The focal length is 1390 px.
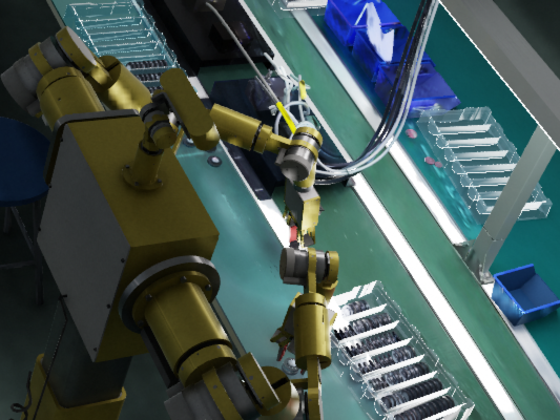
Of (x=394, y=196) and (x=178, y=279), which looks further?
(x=394, y=196)

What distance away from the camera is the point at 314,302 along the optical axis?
2.569m

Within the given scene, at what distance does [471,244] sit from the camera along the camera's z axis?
3305 mm

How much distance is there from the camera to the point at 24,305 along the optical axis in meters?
3.848

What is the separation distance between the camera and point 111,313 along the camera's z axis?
7.596 ft

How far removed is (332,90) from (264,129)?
0.841 metres

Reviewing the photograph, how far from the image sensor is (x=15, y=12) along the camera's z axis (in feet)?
15.654

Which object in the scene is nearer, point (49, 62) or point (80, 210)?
point (80, 210)

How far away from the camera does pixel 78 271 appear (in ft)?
7.893

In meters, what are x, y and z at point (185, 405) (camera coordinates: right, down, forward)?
(-0.144, 0.299, 2.130)

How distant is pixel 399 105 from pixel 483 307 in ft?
1.859

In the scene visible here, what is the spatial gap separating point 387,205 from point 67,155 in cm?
120.7

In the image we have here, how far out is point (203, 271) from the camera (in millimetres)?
2274

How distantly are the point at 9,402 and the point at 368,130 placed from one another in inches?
45.72

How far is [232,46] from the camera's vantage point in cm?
357.0

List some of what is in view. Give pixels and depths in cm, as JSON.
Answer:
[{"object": "small blue bin", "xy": [517, 299], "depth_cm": 329.4}]

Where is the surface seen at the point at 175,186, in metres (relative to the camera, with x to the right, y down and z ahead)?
(-0.175, -0.040, 2.342)

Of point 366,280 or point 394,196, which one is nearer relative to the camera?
point 366,280
